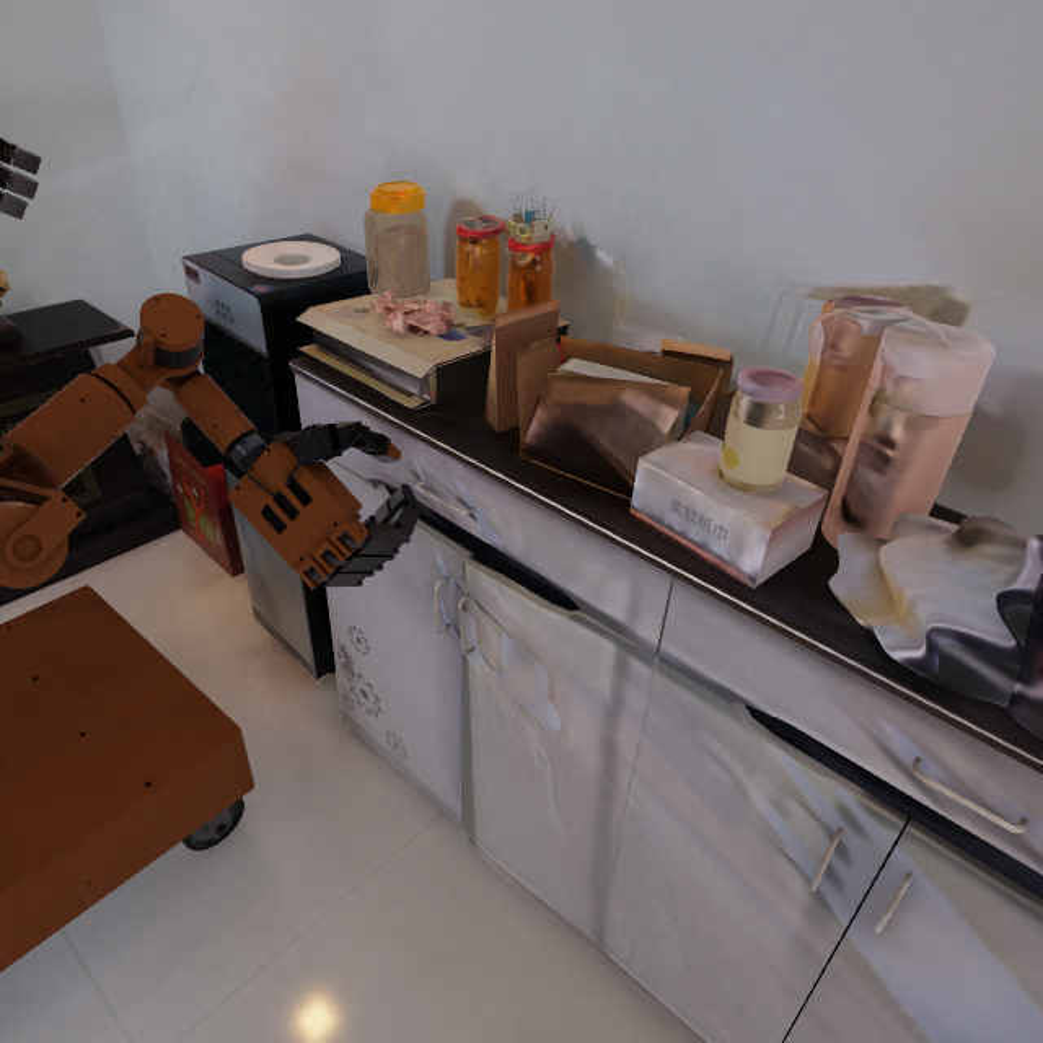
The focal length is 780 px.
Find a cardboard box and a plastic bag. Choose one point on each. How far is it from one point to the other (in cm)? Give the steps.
Cardboard box: at (608, 424), depth ≈ 95.1 cm
Plastic bag: at (921, 592), depth ≈ 74.1 cm
Offset in the image plane ≈ 33.1 cm
Depth offset = 95.1 - 74.1 = 21.0 cm
Total distance = √(offset in the image plane² + depth offset²) = √(33.1² + 21.0²) = 39.2 cm
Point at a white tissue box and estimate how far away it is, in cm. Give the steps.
Location: (686, 466)
Edge pixels: (637, 467), (809, 548)
Size in the image = √((809 - 637)² + (548 - 467)²) = 190 px
Actual size ≈ 21.5 cm
Distance = focal length · actual size / size in the image = 780 · 21.5 / 190 = 88.3 cm
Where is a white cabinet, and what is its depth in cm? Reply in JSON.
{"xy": [471, 499], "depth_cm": 108.4}
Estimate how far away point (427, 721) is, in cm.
145.9
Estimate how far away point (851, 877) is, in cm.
89.1
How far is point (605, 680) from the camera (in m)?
1.043
